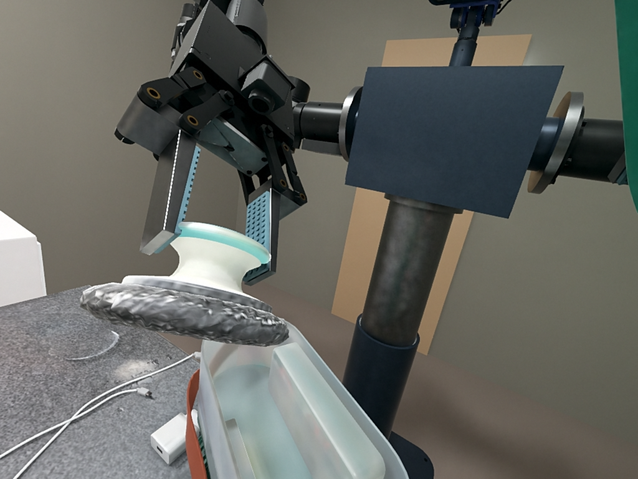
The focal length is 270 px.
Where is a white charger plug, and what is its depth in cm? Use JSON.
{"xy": [174, 440], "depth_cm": 36.7}
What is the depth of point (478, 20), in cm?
48.8
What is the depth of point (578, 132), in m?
0.407
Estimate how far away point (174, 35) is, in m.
0.590
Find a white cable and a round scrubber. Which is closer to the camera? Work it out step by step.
White cable: pixel (196, 353), depth ≈ 55.0 cm
Round scrubber: pixel (211, 272), depth ≈ 12.3 cm
Compare the depths: 12.3 < 55.0
Closer: round scrubber
